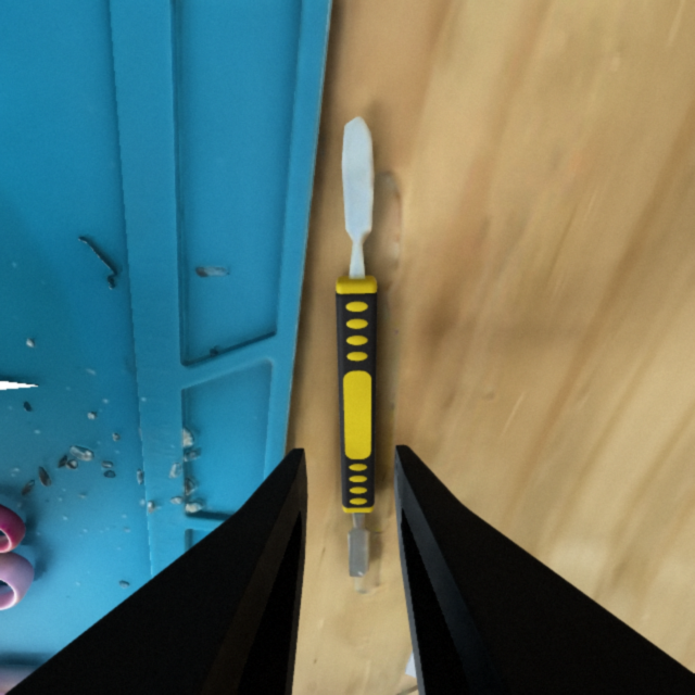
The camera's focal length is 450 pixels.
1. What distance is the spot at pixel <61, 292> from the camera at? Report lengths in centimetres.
11.8 cm or so.
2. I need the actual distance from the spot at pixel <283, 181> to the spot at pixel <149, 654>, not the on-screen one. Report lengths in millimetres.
Around 92 mm.
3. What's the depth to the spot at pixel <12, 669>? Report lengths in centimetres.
It's about 19.1 cm away.
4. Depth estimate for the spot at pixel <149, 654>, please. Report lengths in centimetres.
4.6 cm from the camera.
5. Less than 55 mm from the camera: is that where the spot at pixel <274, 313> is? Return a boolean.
False
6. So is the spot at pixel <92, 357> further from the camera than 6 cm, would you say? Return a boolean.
True
